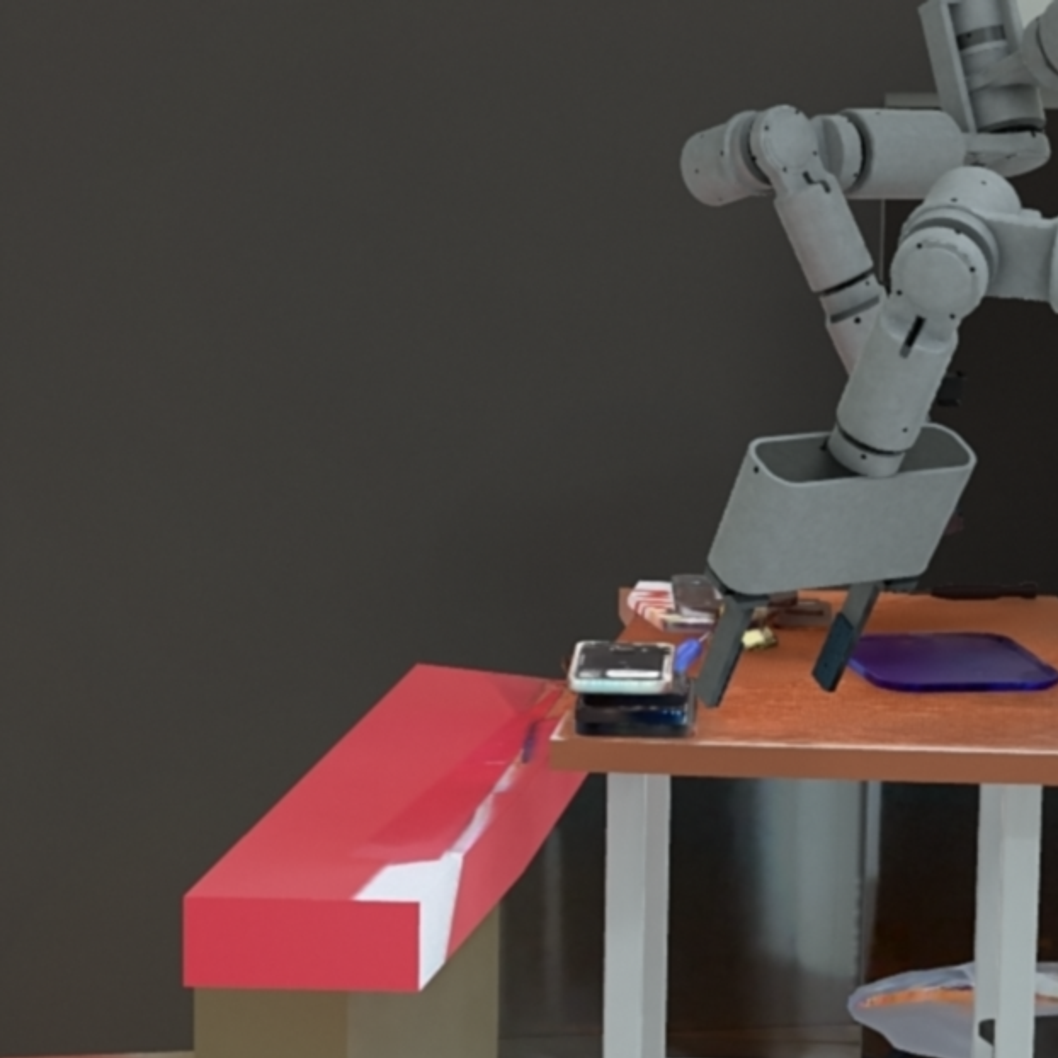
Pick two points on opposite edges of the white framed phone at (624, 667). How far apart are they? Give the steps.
True size ≈ 7.2 cm
Edges: (570, 666), (673, 669)
Size in pixels = √((673 − 570)² + (669 − 666)²) = 103 px
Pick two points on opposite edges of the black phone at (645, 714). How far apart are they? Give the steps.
True size ≈ 7.6 cm
Edges: (575, 708), (685, 718)
Size in pixels = √((685 − 575)² + (718 − 708)²) = 110 px
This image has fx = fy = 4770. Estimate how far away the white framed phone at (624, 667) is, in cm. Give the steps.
Depth = focal length × true size / size in pixels = 4770 × 7.2 / 103 = 333.4 cm
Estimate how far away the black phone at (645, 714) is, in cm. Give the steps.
Depth = focal length × true size / size in pixels = 4770 × 7.6 / 110 = 329.6 cm
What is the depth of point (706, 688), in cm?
301.3
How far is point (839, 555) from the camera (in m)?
2.959
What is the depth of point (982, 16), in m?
3.881
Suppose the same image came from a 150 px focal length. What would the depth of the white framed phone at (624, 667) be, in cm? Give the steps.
Depth = focal length × true size / size in pixels = 150 × 7.2 / 103 = 10.5 cm
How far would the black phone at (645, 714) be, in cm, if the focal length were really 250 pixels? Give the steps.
Depth = focal length × true size / size in pixels = 250 × 7.6 / 110 = 17.3 cm
